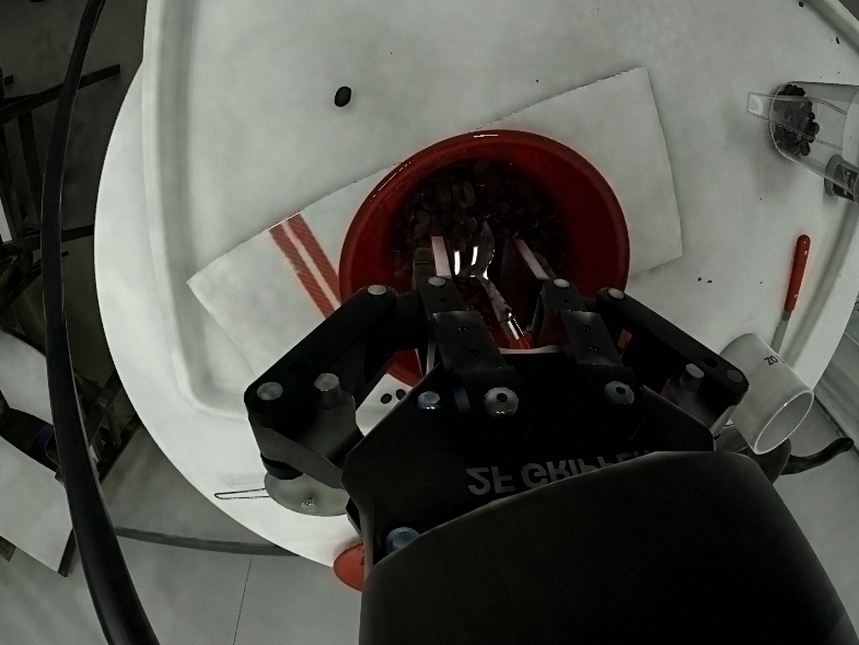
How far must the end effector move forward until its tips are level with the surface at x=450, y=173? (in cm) 7.4 cm
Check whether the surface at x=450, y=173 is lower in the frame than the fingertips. no
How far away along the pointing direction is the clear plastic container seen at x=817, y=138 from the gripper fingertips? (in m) 0.017 m
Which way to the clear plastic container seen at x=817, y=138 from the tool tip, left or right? right
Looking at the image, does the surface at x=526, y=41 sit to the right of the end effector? yes
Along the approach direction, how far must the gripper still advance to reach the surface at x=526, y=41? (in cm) 9.5 cm
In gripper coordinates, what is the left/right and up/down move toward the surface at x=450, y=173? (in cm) left 0.2 cm / up 1.9 cm
